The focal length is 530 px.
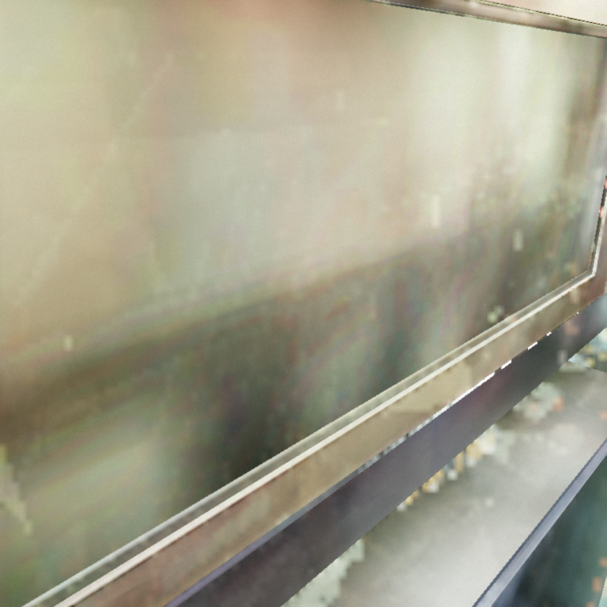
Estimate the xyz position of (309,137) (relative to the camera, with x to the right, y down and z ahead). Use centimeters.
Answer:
(0.4, -10.3, 32.8)

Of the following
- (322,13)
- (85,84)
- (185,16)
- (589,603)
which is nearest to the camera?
(85,84)

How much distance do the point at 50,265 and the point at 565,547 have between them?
0.717 meters

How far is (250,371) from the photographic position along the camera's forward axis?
34.1 cm

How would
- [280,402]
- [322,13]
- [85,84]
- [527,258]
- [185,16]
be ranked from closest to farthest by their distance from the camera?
1. [85,84]
2. [185,16]
3. [322,13]
4. [280,402]
5. [527,258]

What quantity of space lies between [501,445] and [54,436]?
628mm

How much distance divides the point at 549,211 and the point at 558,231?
47 mm

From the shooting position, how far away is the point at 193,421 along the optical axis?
1.044 ft

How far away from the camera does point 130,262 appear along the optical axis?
0.869 feet

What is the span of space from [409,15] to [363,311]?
212 mm

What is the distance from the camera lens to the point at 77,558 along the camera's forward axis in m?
0.285

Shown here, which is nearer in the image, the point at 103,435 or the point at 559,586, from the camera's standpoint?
the point at 103,435

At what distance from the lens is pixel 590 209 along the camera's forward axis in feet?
2.321

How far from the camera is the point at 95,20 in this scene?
0.226 meters

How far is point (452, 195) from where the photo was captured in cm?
45.9

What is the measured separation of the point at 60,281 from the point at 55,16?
0.111m

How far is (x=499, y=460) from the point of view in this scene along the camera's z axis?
0.699 metres

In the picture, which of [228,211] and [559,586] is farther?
[559,586]

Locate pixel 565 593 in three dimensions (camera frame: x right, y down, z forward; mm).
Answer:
(380, 421, 763)

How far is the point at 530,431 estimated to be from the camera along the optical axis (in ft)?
2.486

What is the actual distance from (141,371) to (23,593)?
12.5cm

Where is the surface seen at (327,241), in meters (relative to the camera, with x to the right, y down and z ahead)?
(0.017, -0.043, 0.362)

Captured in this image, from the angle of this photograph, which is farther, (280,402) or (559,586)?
(559,586)
